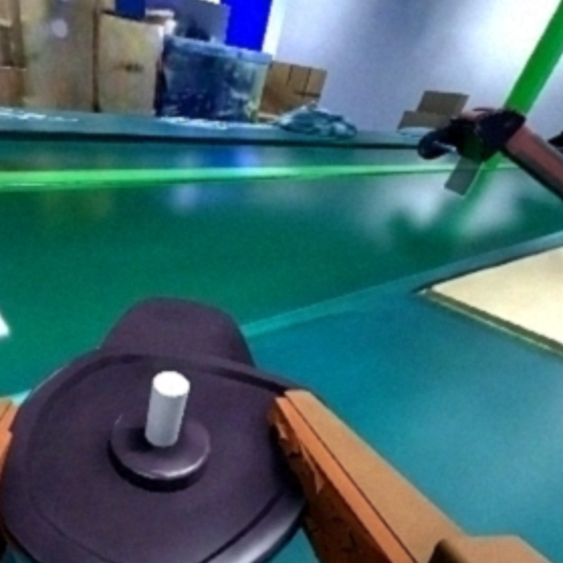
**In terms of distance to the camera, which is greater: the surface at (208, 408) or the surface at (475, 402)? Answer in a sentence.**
It would be the surface at (475, 402).

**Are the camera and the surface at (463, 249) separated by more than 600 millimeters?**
No.

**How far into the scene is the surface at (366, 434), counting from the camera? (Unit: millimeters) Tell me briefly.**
About 136 millimeters.

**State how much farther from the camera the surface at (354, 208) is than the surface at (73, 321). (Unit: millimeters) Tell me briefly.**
390 millimeters farther.

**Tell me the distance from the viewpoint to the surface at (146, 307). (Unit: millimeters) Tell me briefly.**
Roughly 111 millimeters.

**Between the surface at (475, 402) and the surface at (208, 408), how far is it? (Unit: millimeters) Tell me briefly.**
Just about 145 millimeters.

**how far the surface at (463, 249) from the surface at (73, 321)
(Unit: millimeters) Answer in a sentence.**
It's about 396 millimeters.

